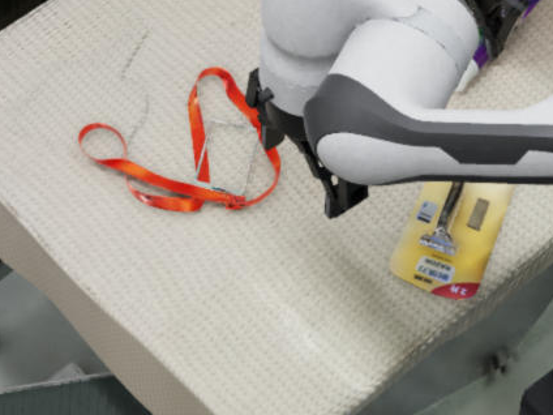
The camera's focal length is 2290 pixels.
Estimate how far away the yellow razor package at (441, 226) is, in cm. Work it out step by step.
Real size ≈ 9.6 cm
Edges: (409, 215), (494, 246)
Apparent size = √((494 - 409)² + (246 - 215)²) = 90 px
Depth = focal length · real size / apparent size = 2290 · 9.6 / 90 = 244.3 cm
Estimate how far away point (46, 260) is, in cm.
243.0
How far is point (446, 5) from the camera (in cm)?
183.4
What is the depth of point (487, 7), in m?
2.473
